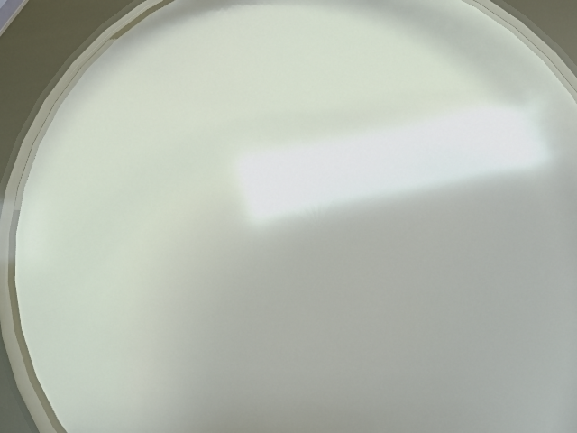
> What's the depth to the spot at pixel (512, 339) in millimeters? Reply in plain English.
The depth is 39 millimetres.
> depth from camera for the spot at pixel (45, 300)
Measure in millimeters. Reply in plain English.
That's 40 millimetres.
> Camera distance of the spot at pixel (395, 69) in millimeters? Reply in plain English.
The spot at pixel (395, 69) sits about 44 millimetres away.
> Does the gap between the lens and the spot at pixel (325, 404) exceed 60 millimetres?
No.
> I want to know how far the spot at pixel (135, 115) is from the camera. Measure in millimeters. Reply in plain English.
I'd estimate 43 millimetres.
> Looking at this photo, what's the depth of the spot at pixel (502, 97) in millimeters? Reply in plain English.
Maybe 43 millimetres.
